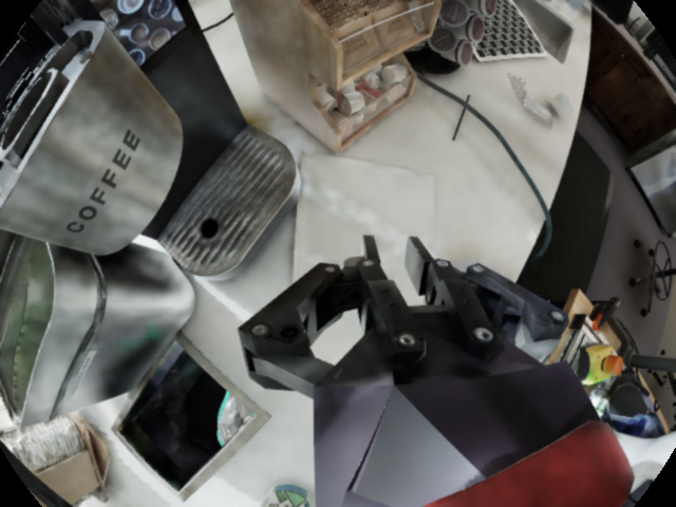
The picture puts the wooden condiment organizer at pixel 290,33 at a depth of 19.1 cm.
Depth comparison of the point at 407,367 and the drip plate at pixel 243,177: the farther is the drip plate at pixel 243,177.
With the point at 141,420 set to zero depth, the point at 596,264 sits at 80.8 cm.
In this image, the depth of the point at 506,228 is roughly 34.1 cm.
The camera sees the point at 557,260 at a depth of 120.4 cm.
